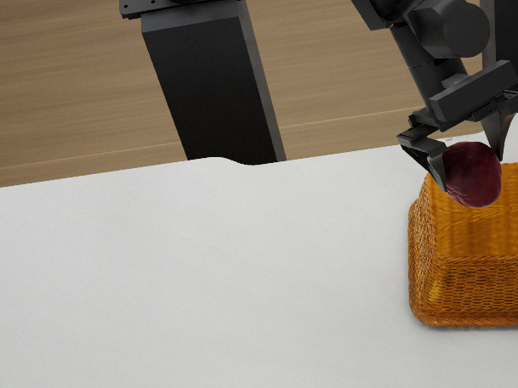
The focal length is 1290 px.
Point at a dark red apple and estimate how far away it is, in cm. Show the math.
Pixel: (470, 170)
Edges: (472, 141), (472, 207)
Span in pixels = 207 − 141 = 66 px
Real span ≈ 7.5 cm
Depth = focal length × real span / span in pixels = 1290 × 7.5 / 66 = 146.6 cm
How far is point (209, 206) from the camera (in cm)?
175.9
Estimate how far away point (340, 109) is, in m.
2.812
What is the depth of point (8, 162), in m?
2.873
